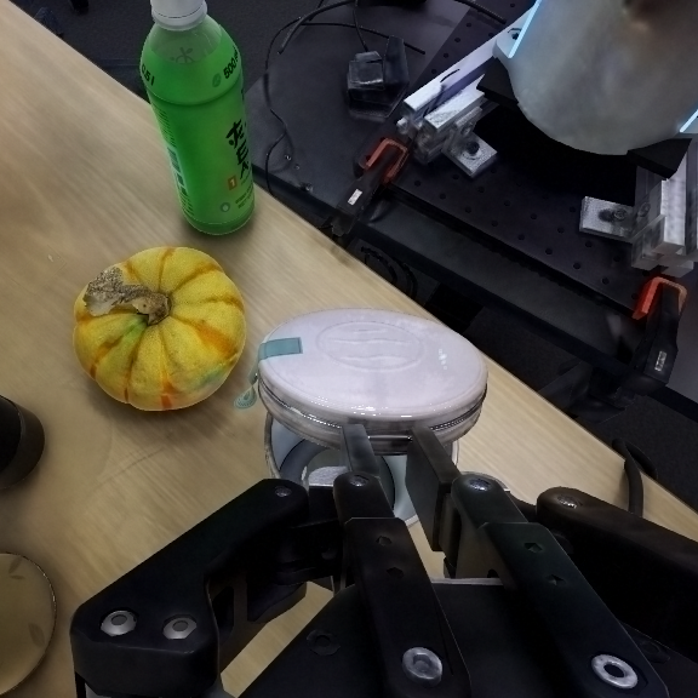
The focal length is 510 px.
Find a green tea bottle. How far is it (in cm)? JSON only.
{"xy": [222, 196], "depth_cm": 40.9}
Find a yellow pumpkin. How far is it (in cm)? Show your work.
Position in the image: (171, 332)
Endpoints: (74, 329), (245, 329)
Span in pixels = 245 - 74 = 171 px
Real span ~ 12.3 cm
Depth = focal length * real span / span in pixels = 510 * 12.3 / 171 = 36.7 cm
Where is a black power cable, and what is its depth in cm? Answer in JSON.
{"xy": [647, 463], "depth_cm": 42.9}
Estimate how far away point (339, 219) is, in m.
0.425
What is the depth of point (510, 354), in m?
1.179
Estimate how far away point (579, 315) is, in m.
0.425
